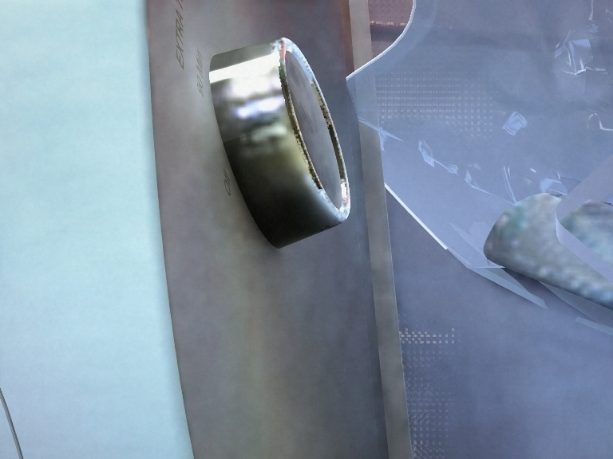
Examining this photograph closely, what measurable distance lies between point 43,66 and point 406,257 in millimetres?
239

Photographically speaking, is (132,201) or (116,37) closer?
(132,201)

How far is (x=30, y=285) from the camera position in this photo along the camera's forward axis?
454mm

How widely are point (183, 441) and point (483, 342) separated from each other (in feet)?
0.86

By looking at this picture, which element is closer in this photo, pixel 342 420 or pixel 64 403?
pixel 64 403

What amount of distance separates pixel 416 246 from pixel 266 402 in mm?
219

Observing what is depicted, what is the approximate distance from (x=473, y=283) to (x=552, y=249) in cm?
2.7

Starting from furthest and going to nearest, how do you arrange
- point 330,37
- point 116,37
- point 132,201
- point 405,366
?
point 330,37 → point 405,366 → point 116,37 → point 132,201

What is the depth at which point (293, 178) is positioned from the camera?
21.56 inches

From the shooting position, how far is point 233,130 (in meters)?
0.55

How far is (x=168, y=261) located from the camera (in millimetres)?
466

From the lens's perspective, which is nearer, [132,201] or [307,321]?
[132,201]

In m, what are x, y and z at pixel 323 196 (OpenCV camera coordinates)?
(0.004, -0.008, 0.552)

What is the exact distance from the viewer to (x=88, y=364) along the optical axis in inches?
17.46

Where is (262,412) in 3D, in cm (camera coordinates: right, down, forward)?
(-0.9, 4.0, 50.1)

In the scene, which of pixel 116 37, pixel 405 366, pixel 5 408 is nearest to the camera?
pixel 5 408

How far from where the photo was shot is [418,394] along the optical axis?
668 millimetres

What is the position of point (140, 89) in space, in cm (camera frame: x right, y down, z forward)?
(-3.6, -3.0, 49.3)

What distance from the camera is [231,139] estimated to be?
21.54 inches

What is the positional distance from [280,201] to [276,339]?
0.04 meters

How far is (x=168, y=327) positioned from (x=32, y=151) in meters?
0.06

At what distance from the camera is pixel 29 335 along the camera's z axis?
0.45 m

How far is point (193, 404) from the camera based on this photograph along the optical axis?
17.69 inches
